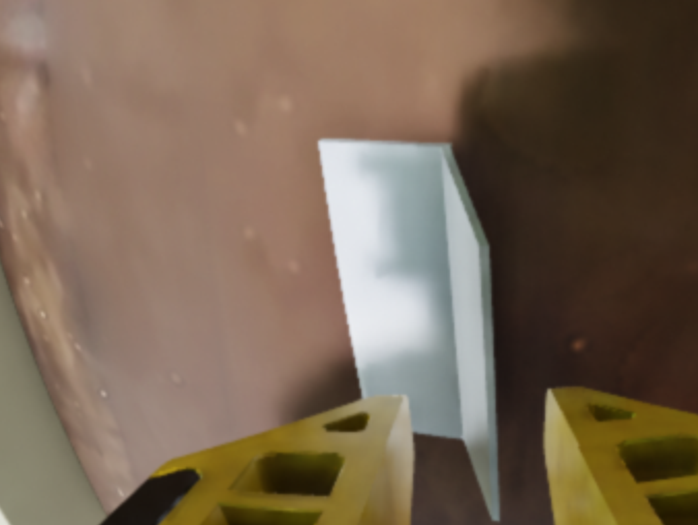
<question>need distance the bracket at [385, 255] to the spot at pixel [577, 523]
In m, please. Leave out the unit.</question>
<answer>0.057</answer>
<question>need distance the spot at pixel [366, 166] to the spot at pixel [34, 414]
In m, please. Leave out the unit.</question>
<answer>0.146</answer>
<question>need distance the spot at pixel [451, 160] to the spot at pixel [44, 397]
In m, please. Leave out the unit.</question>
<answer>0.158</answer>
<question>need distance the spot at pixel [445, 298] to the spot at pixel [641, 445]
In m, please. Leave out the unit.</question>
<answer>0.050</answer>
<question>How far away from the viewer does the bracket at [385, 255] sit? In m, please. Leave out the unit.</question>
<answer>0.110</answer>
